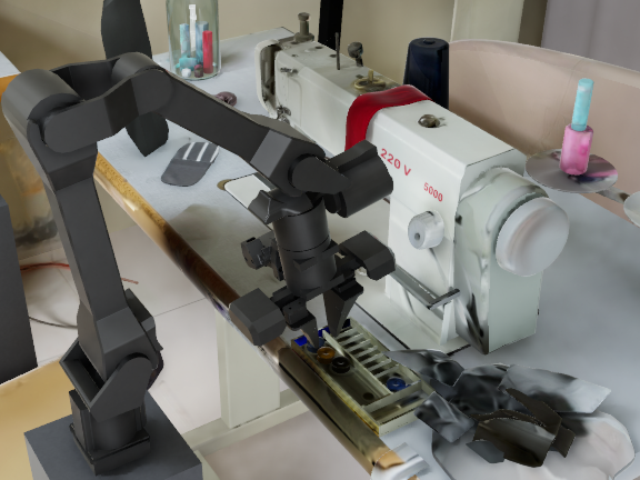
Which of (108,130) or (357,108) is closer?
(108,130)

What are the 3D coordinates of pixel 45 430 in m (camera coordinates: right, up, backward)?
(-0.293, -0.203, -1.003)

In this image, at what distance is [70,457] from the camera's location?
0.97 metres

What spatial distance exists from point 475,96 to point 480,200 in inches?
36.32

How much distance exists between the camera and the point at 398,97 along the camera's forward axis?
115.9cm

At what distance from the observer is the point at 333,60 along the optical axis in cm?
127.0

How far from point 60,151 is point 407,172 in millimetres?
464

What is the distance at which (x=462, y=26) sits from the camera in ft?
10.36

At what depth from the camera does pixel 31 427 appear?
138.1 centimetres

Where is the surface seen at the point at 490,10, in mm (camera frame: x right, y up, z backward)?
(559, 753, -3141)

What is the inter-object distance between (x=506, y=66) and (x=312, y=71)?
650 mm

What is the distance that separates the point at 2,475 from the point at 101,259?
1.955 ft

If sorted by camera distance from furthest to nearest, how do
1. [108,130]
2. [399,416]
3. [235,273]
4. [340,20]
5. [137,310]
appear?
[340,20] > [235,273] > [399,416] > [137,310] > [108,130]

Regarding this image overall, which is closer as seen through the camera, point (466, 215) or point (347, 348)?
point (466, 215)

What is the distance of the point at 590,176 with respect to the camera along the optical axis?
126.6cm

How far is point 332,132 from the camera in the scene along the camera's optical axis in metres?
1.22

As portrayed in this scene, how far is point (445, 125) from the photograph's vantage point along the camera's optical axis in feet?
3.59
